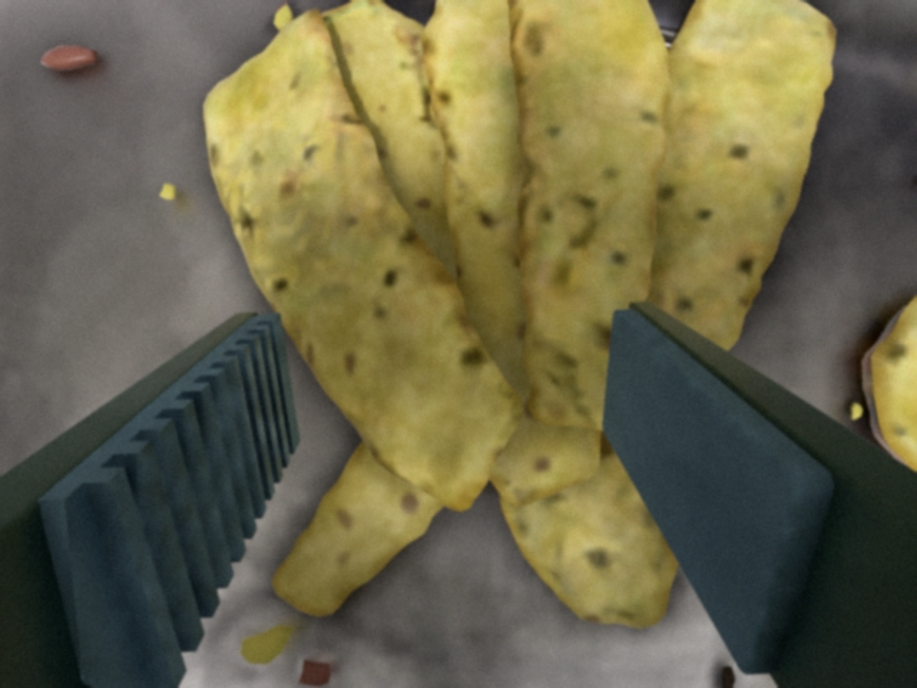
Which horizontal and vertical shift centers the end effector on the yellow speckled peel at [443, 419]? left: 0.1 cm, down: 3.0 cm
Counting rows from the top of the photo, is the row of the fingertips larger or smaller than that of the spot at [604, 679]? smaller
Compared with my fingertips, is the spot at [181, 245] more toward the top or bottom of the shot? top
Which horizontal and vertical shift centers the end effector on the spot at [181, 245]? left: 8.8 cm, up: 0.6 cm
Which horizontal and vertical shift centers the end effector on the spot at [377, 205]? left: 1.9 cm, up: 2.2 cm
